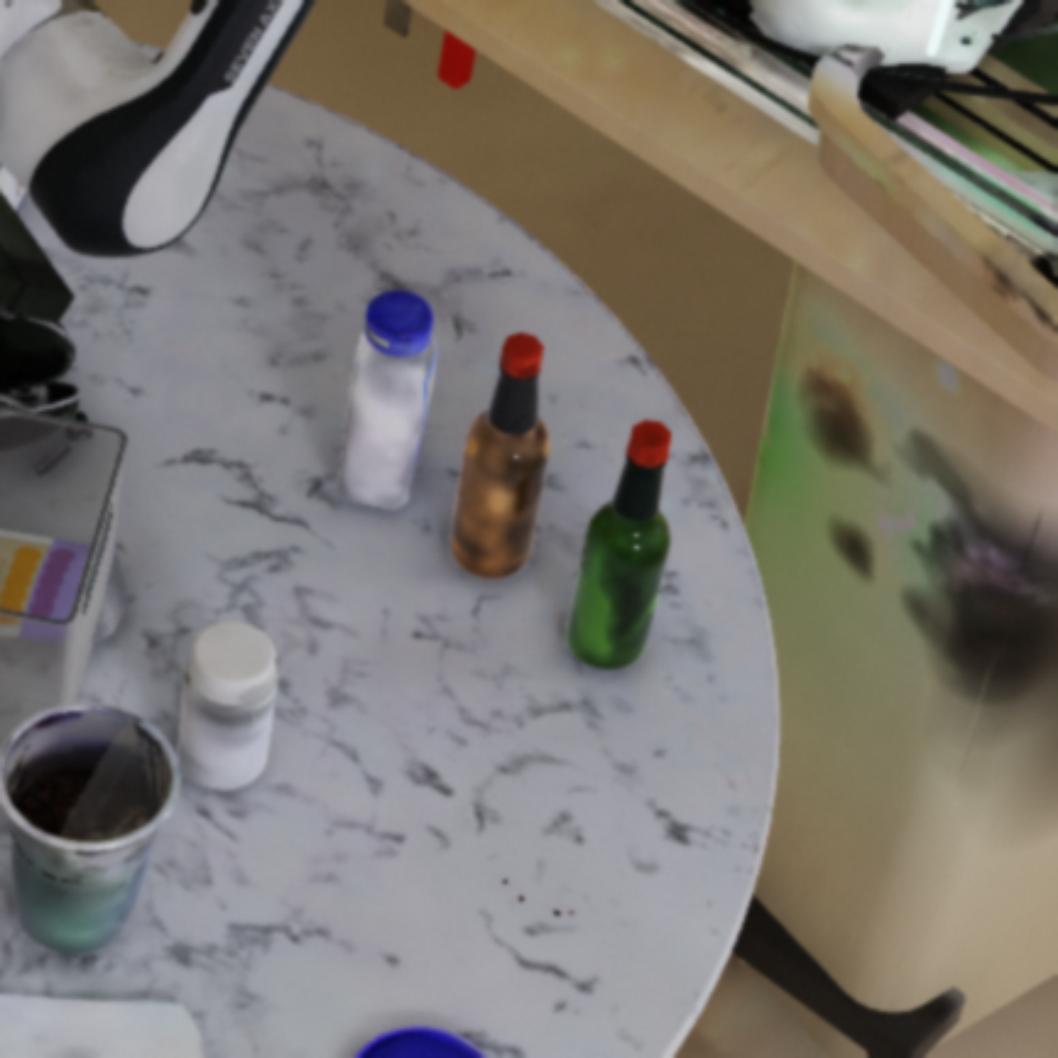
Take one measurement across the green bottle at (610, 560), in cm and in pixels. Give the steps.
Real size ≈ 4.7 cm
Edge pixels: (582, 555), (663, 572)
Size in the image = sqrt((663 - 582)^2 + (572 - 555)^2) = 83 px
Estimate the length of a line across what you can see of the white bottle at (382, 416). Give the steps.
Real size ≈ 4.6 cm
Edge pixels: (348, 410), (425, 424)
Size in the image = sqrt((425 - 348)^2 + (424 - 410)^2) = 78 px
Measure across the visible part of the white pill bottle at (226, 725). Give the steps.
Real size ≈ 5.1 cm
Edge pixels: (181, 720), (271, 731)
Size in the image = sqrt((271 - 181)^2 + (731 - 720)^2) = 91 px
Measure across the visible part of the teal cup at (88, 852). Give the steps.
Real size ≈ 14.3 cm
Edge pixels: (88, 703), (88, 952)
Size in the image = 952 - 703 = 249 px
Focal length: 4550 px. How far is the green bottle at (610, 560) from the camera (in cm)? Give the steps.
Depth = focal length * real size / size in the image = 4550 * 4.7 / 83 = 257.7 cm
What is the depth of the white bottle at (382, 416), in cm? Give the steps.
Depth = focal length * real size / size in the image = 4550 * 4.6 / 78 = 268.3 cm
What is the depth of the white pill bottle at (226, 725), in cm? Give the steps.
Depth = focal length * real size / size in the image = 4550 * 5.1 / 91 = 255.0 cm
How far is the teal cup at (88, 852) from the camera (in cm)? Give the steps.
Depth = focal length * real size / size in the image = 4550 * 14.3 / 249 = 261.3 cm
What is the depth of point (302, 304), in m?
2.862
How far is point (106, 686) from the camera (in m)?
2.650
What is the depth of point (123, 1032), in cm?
248.8
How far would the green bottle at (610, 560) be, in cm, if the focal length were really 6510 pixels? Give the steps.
Depth = focal length * real size / size in the image = 6510 * 4.7 / 83 = 368.6 cm
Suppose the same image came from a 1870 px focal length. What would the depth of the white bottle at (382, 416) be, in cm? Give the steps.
Depth = focal length * real size / size in the image = 1870 * 4.6 / 78 = 110.3 cm
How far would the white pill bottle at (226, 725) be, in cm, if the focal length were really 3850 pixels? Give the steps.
Depth = focal length * real size / size in the image = 3850 * 5.1 / 91 = 215.8 cm
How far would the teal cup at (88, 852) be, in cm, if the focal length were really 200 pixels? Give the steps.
Depth = focal length * real size / size in the image = 200 * 14.3 / 249 = 11.5 cm
